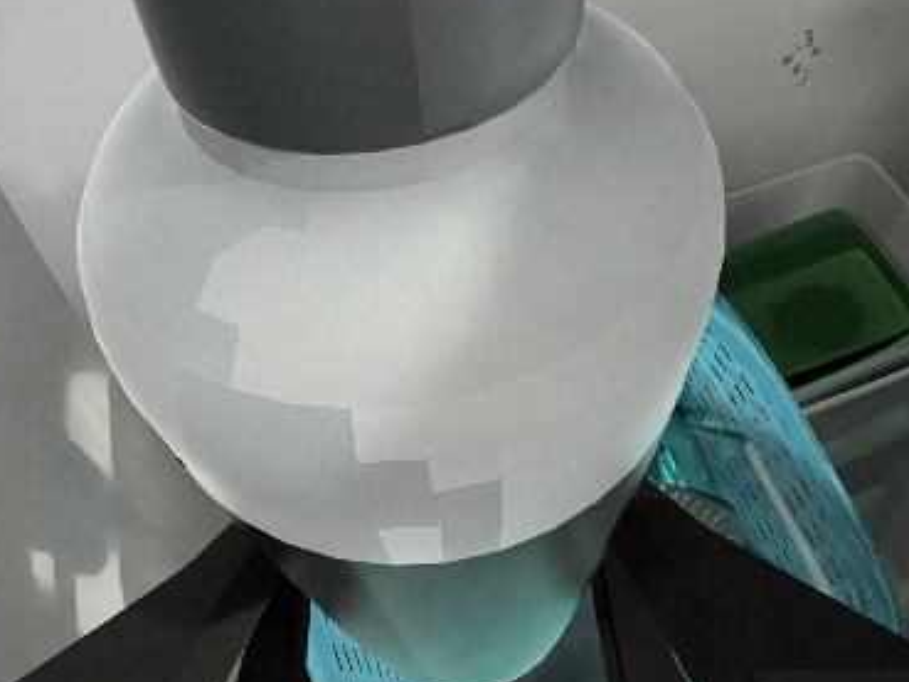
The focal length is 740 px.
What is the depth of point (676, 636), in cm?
6.8
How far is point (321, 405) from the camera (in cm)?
3.8
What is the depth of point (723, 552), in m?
0.071
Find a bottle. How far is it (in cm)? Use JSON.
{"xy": [498, 291], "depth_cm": 3.8}
